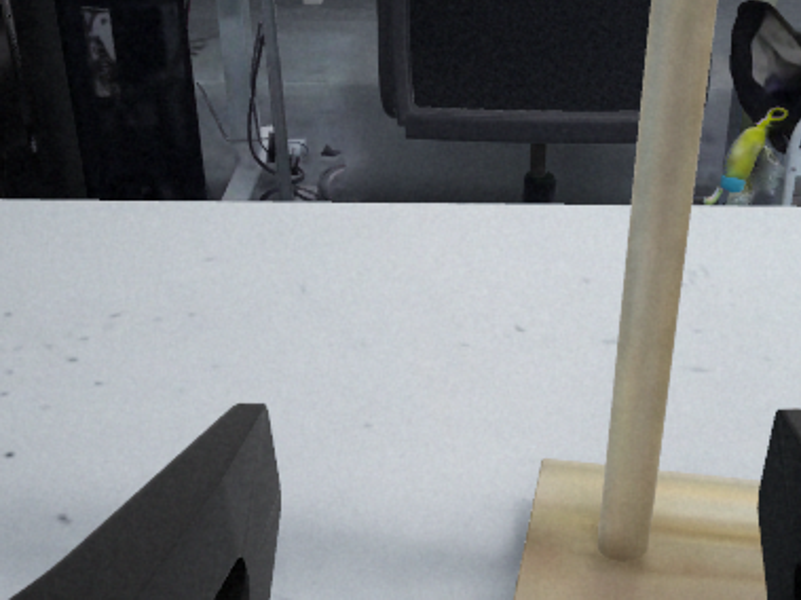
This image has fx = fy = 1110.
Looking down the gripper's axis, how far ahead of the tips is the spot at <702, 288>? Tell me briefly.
Estimated 336 mm.

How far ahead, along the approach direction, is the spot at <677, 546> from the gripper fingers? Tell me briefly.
Approximately 138 mm.

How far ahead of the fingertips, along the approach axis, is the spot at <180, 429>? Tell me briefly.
Estimated 218 mm.

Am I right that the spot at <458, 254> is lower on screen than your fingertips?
No.

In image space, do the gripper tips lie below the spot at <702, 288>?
Yes.

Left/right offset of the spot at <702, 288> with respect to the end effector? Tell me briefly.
Around 83 mm to the right.

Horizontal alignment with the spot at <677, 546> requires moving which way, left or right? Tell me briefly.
The spot at <677, 546>? right.

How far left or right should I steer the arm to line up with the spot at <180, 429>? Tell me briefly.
About 127 mm to the left, I think.

